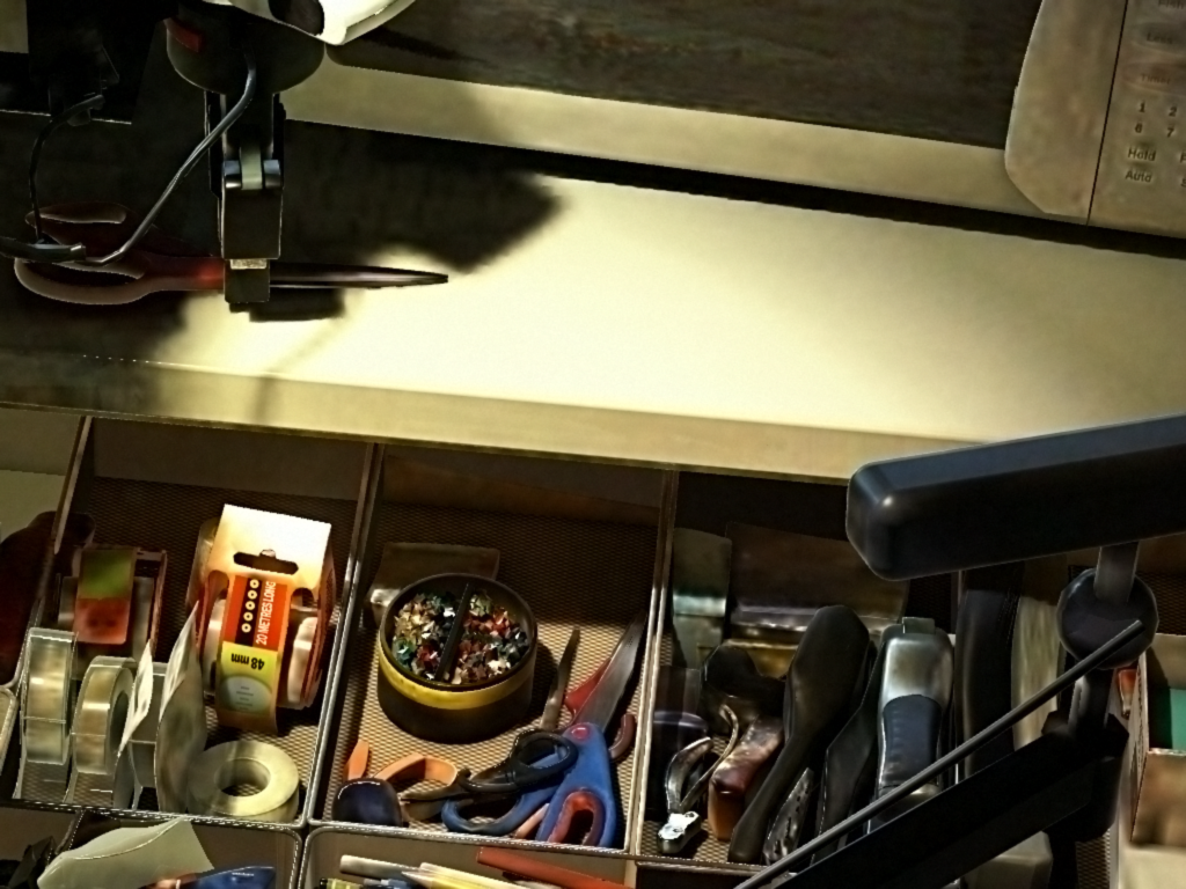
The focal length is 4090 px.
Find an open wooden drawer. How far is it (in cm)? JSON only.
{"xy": [396, 487], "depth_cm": 218.1}
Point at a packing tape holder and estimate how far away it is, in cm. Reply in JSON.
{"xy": [265, 653], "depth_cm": 200.7}
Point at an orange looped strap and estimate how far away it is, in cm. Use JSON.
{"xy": [396, 770], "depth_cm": 200.3}
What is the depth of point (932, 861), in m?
1.24
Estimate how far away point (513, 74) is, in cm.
202.1
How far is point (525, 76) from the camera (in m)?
2.02
